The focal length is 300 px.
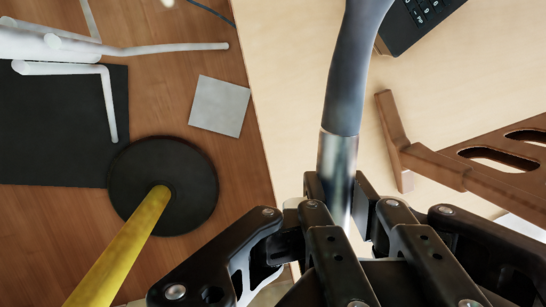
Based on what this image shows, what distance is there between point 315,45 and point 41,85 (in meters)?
0.976

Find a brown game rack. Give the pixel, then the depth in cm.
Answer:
(522, 154), 17.7 cm

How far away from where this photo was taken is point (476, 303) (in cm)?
6.9

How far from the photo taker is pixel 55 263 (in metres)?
1.045

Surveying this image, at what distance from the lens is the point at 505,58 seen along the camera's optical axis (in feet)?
0.825

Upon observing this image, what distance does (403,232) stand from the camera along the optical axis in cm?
9.7

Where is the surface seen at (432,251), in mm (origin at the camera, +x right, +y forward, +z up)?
(46, 87, -28)

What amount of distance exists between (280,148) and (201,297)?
0.590 ft

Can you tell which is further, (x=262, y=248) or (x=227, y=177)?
(x=227, y=177)

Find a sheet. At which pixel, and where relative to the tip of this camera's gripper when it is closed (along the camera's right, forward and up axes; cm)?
(211, 114), offset (-22.7, 79.0, 14.1)

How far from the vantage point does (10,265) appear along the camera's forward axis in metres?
1.029

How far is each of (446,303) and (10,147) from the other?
1.202m

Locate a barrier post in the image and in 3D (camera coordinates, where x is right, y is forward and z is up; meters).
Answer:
(154, 191), at (-0.345, 0.890, -0.111)

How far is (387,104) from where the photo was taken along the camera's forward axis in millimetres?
239

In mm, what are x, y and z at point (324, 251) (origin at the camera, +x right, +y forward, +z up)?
(15, 88, -28)

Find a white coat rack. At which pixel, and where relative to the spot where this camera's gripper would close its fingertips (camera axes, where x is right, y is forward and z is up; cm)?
(49, 46), offset (-32.4, 22.7, 15.9)

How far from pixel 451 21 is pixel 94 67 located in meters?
0.598

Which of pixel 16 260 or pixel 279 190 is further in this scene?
pixel 16 260

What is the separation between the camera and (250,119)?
3.238 ft

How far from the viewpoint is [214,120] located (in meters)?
0.963

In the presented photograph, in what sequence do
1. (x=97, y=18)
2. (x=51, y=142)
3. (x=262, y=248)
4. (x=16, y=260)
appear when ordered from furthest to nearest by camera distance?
(x=16, y=260)
(x=51, y=142)
(x=97, y=18)
(x=262, y=248)
